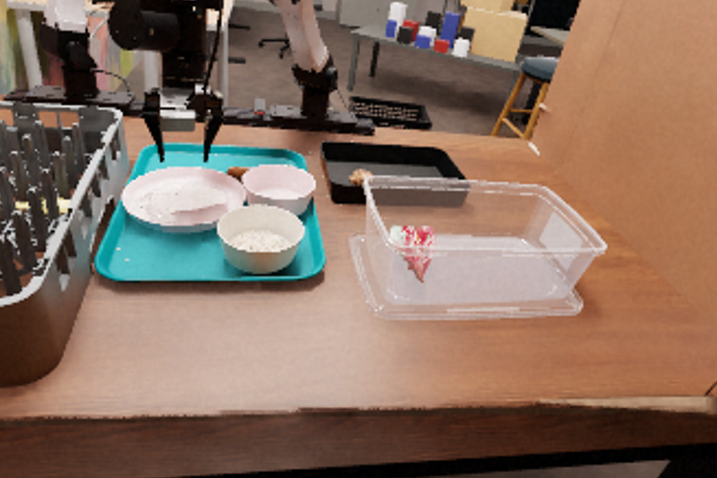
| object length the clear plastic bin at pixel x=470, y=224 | 33.1 centimeters |
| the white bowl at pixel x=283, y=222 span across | 11.4 centimeters |
